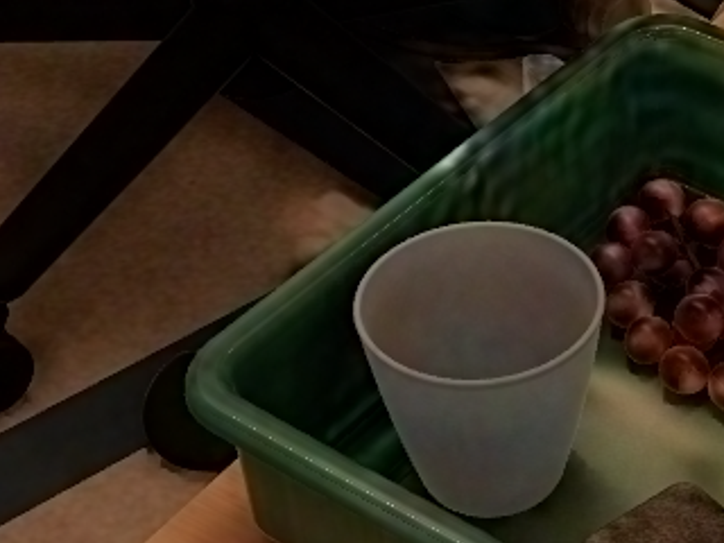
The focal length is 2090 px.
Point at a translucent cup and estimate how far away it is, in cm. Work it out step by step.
Location: (453, 342)
Edges: (449, 226), (549, 493)
Span in pixels = sqrt((549 - 449)**2 + (493 - 226)**2) = 285 px
Physical span ~ 9.9 cm
Depth = focal length * physical span / span in pixels = 2090 * 9.9 / 285 = 72.6 cm
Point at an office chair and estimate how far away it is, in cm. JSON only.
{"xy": [209, 41], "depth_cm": 153.6}
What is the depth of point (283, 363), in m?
0.715
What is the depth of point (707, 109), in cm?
85.2
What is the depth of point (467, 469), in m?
0.700
